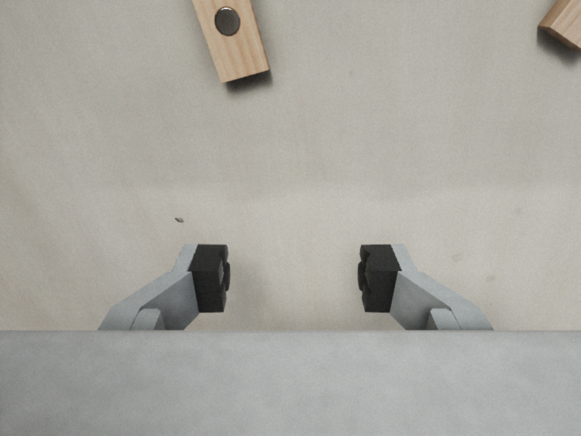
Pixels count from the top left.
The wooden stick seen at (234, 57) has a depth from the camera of 11.9 cm.
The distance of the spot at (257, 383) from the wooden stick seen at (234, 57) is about 10.1 cm.
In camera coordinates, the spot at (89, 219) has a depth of 16.4 cm.
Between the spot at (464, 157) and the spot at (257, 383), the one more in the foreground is the spot at (257, 383).
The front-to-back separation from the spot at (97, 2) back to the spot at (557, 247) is 5.6 cm.
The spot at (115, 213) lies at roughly 16.2 cm from the camera.
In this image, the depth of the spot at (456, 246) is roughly 17.2 cm.
